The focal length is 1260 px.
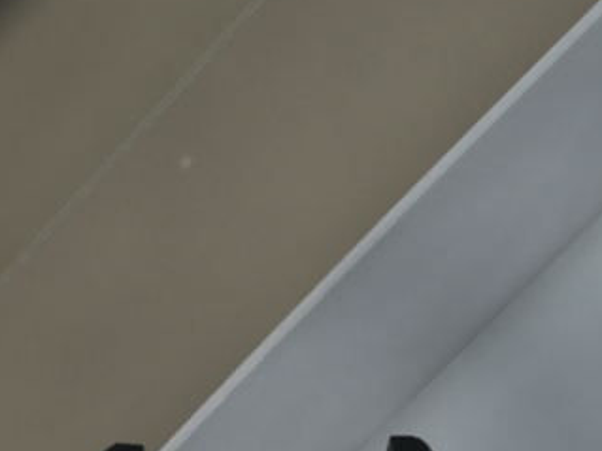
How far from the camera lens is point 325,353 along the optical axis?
7.08 inches

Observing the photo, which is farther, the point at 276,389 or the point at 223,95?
the point at 223,95

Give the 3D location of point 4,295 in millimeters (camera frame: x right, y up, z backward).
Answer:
(-59, -14, -253)

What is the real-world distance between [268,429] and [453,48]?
77mm

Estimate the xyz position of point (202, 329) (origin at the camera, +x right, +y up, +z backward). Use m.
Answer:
(-0.018, -0.019, -0.233)

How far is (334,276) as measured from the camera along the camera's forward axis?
166mm

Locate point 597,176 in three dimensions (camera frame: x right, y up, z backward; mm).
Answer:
(45, 8, -194)

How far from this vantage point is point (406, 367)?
0.202 meters

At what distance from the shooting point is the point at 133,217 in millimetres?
243

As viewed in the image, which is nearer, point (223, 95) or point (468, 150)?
point (468, 150)

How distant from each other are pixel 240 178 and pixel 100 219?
0.102ft

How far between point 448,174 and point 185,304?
3.36 inches

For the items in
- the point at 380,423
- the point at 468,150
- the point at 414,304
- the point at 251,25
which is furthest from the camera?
the point at 251,25

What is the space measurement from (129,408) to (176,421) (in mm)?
11

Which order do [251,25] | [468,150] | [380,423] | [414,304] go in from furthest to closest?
[251,25], [380,423], [414,304], [468,150]

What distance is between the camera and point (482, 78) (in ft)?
0.714

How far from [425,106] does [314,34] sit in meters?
0.027

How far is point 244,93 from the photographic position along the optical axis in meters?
0.237

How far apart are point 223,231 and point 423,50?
5.0cm

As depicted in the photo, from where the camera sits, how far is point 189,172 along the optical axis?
239 mm

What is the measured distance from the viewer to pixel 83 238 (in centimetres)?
24.7

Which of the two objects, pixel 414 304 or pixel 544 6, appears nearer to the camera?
pixel 414 304

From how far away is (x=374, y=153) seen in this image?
22.4cm
